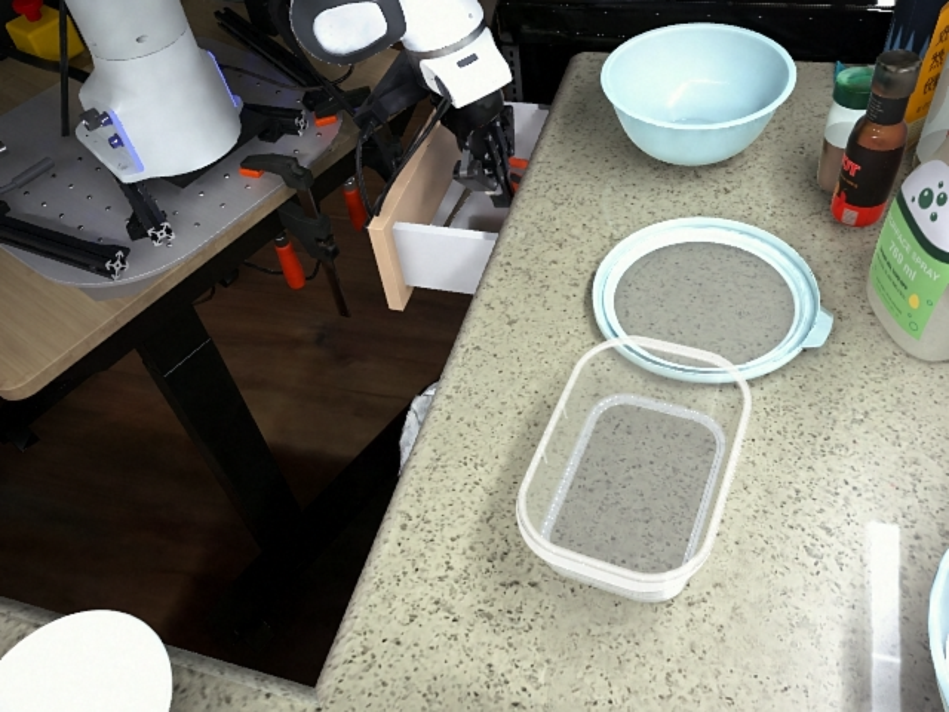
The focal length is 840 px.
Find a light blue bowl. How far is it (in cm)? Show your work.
Position in the image: (697, 82)
Opposite edges: (624, 128), (779, 44)
Span in the image = sqrt((779 - 624)^2 + (128 - 44)^2) = 176 px
Actual span: about 17.9 cm
Depth = focal length * actual span / span in the image = 840 * 17.9 / 176 = 85.4 cm
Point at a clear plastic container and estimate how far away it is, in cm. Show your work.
Position in the image: (614, 454)
Opposite edges: (593, 586), (674, 342)
Span in the image = sqrt((674 - 593)^2 + (586 - 342)^2) = 257 px
Actual span: about 19.0 cm
Depth = focal length * actual span / span in the image = 840 * 19.0 / 257 = 62.1 cm
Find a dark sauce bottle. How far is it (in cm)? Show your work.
Position in the image: (866, 169)
Opposite edges: (845, 149), (899, 167)
Span in the image = sqrt((899 - 845)^2 + (167 - 149)^2) = 57 px
Actual span: about 4.7 cm
Depth = focal length * actual span / span in the image = 840 * 4.7 / 57 = 69.3 cm
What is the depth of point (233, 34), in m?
1.232
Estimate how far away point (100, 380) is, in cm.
196.2
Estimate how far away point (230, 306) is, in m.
2.071
